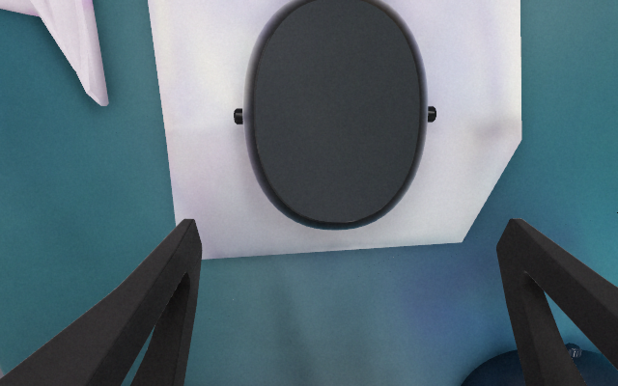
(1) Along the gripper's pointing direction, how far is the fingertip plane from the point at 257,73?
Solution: 6.0 cm
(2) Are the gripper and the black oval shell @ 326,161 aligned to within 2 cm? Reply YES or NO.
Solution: YES
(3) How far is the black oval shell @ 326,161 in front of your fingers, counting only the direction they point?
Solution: 4.1 cm
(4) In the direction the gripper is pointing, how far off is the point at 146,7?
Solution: 9.8 cm
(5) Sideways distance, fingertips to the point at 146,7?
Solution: 8.0 cm to the left
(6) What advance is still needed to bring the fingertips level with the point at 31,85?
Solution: 8.0 cm
